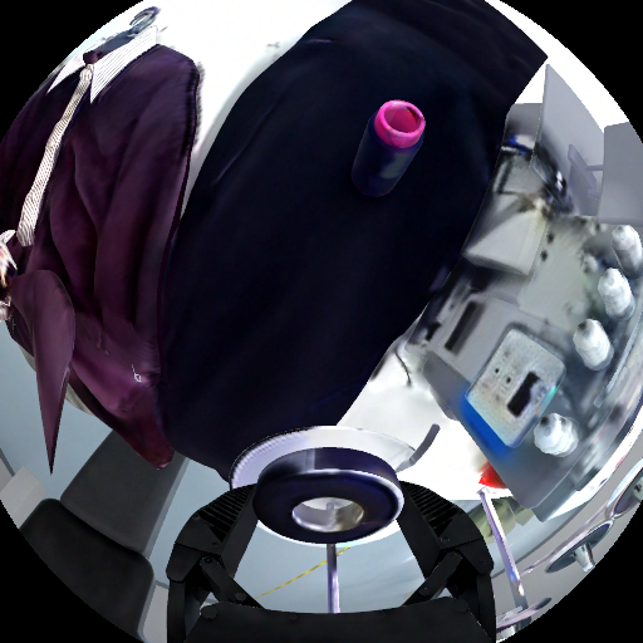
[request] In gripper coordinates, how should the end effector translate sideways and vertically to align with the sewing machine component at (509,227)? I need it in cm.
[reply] To line the gripper up with the sewing machine component at (509,227) in its own frame, it should move 15.4 centimeters to the right and 18.8 centimeters up.
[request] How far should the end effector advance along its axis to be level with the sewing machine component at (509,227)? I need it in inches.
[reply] In the pointing direction, the distance still to close between the jaws and the sewing machine component at (509,227) is 0.6 inches.
